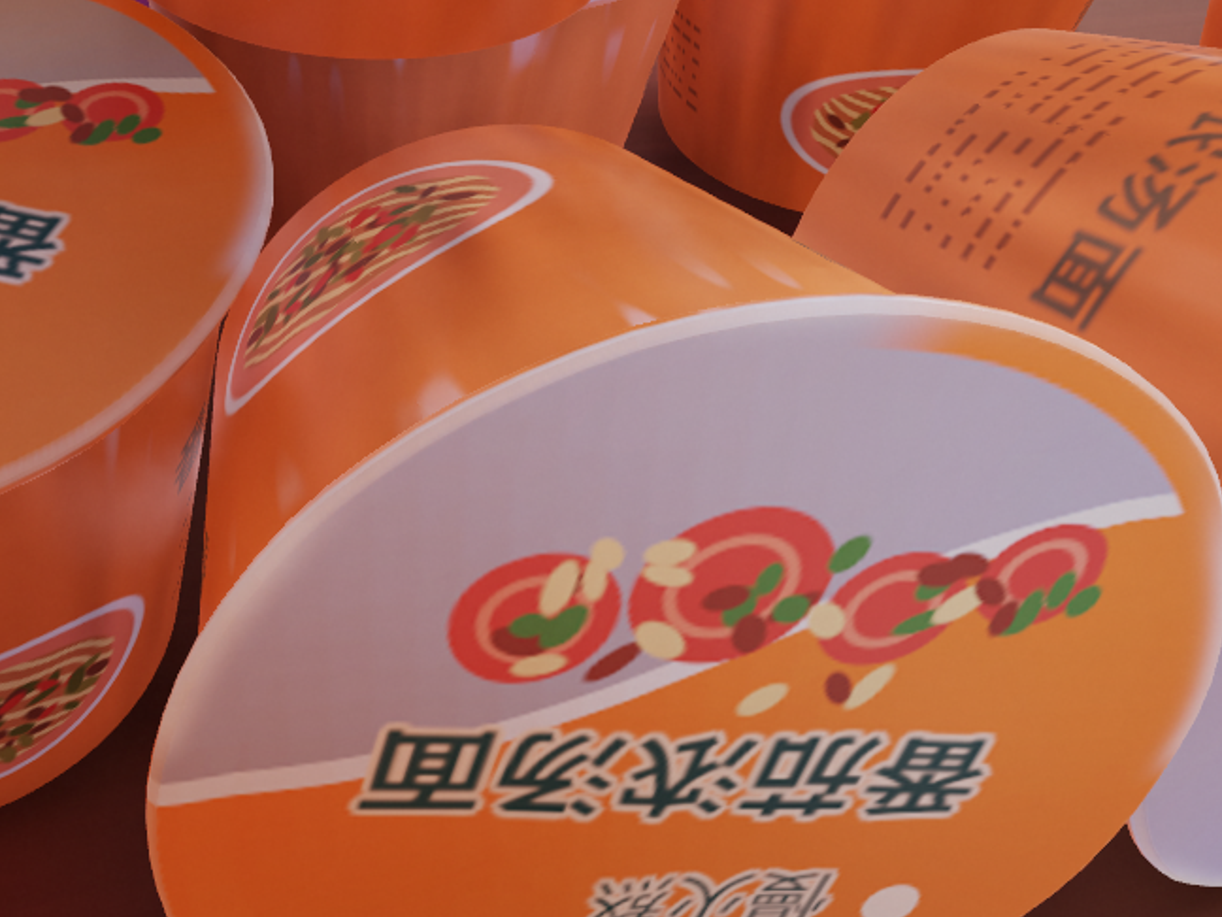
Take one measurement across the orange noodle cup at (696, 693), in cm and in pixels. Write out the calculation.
Real span ≈ 13.1 cm
Opposite edges: (207, 491), (1093, 857)
Span in the image = sqrt((1093 - 207)^2 + (857 - 491)^2) = 959 px
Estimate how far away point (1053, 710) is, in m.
0.181
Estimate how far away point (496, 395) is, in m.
0.146
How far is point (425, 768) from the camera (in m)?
0.174
